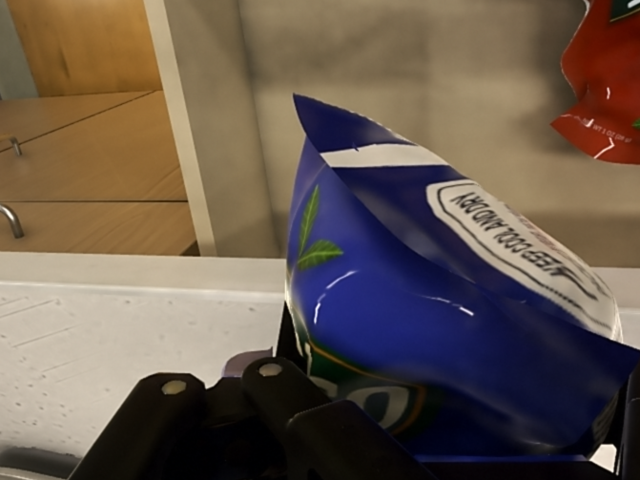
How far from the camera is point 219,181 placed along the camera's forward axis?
0.375 m

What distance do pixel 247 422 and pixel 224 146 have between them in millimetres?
287

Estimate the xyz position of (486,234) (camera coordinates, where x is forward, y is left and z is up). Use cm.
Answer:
(10.9, -3.1, 0.1)

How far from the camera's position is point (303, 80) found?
0.404 metres

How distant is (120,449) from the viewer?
95 mm

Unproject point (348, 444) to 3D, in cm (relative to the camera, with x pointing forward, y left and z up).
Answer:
(9.0, -0.4, -3.1)

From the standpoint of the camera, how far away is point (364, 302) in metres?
0.110

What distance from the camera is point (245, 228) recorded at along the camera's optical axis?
0.412 metres

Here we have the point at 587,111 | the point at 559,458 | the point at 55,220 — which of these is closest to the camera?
the point at 559,458

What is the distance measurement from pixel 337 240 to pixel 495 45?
288 millimetres

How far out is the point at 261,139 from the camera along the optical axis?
0.434m

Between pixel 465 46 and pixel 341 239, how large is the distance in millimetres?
287

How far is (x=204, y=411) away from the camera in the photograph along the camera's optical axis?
0.374ft

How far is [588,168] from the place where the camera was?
0.374 metres

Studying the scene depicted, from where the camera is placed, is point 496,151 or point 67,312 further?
point 496,151

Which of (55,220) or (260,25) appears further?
(55,220)

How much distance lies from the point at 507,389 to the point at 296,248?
2.22 inches
